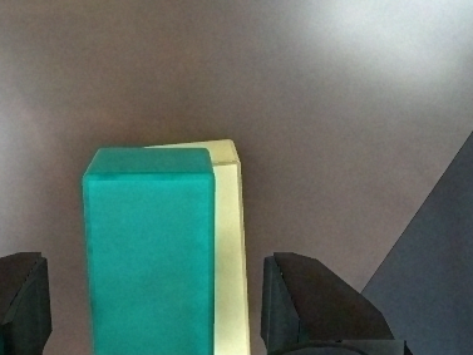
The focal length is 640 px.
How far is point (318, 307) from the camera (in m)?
0.12
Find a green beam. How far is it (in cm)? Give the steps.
Location: (136, 208)
Edges: (88, 253), (214, 253)
Apparent span = 214 - 88 = 126 px
Actual span ~ 2.9 cm
Distance from the camera = focal length * actual span / apparent span = 640 * 2.9 / 126 = 14.7 cm
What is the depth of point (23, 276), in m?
0.14
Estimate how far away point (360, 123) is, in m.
0.19
